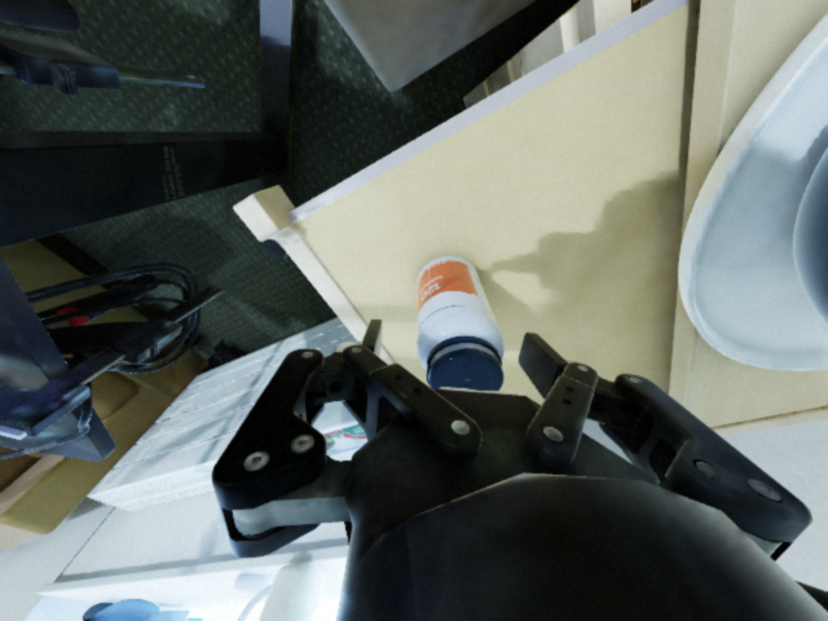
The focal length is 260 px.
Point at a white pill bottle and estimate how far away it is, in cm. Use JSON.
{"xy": [458, 320], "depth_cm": 13.8}
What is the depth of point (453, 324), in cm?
13.7
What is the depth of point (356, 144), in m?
0.743
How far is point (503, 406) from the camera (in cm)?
8.8
